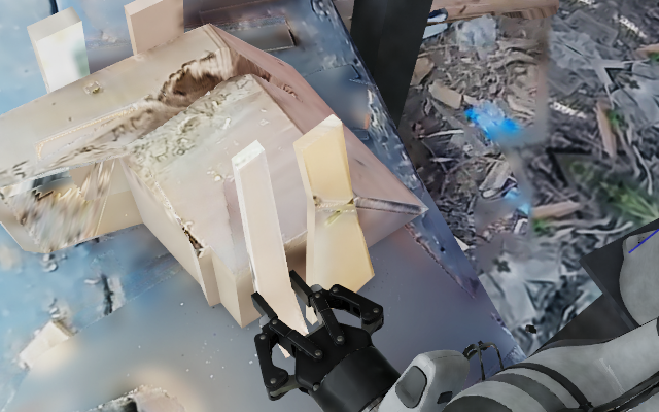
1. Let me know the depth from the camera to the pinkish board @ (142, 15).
72.1 cm
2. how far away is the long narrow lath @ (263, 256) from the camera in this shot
60.6 cm
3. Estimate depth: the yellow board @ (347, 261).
74.8 cm
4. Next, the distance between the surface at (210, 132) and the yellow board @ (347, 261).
22.1 cm
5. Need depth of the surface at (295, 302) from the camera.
68.8 cm
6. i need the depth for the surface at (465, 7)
190.5 cm
